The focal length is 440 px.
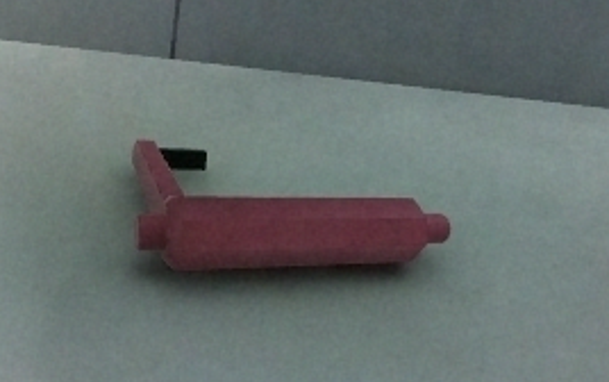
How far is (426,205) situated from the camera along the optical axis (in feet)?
0.424

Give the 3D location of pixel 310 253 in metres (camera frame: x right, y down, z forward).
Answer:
(-0.001, 0.011, 0.077)

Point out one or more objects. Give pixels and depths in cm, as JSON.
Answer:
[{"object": "pink octagonal rod", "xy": [351, 239], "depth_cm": 8.0}]

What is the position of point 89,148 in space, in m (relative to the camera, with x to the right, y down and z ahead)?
(-0.062, -0.012, 0.112)

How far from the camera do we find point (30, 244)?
6.7 cm

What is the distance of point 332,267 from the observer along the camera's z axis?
0.285 ft

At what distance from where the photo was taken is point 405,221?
86 millimetres

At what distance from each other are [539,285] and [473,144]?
119 millimetres

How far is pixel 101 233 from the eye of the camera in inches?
2.99

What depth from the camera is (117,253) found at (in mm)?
72

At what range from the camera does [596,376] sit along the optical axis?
78mm

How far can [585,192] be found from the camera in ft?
0.575

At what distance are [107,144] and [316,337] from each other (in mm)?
86
